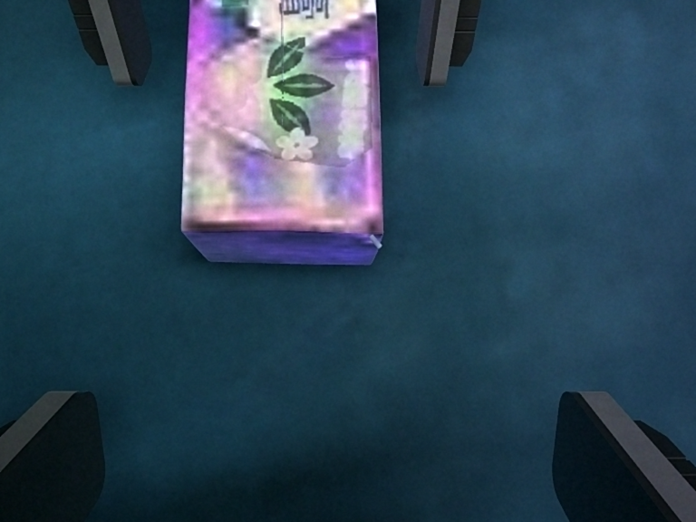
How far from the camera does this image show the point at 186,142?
153 millimetres

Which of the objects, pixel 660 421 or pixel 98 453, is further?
pixel 660 421

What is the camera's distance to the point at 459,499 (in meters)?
0.174

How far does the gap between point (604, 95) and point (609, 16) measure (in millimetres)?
33

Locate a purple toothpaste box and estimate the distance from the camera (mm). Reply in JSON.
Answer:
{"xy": [279, 86], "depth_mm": 157}

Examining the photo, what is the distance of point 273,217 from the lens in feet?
0.488

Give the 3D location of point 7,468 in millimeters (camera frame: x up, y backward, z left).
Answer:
(-29, -78, 47)

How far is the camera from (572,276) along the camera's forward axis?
189mm

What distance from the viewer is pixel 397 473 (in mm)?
175

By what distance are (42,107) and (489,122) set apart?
15.8 centimetres

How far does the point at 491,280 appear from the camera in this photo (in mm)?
188

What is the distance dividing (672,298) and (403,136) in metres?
0.106

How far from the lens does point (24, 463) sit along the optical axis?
8.1cm

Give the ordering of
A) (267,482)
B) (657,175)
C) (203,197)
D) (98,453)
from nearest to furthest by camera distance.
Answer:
1. (98,453)
2. (203,197)
3. (267,482)
4. (657,175)

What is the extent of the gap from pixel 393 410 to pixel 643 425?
0.302 feet

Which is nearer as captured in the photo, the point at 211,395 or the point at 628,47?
the point at 211,395

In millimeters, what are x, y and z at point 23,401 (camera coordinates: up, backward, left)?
(-44, -176, 102)

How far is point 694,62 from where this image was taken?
0.682 feet
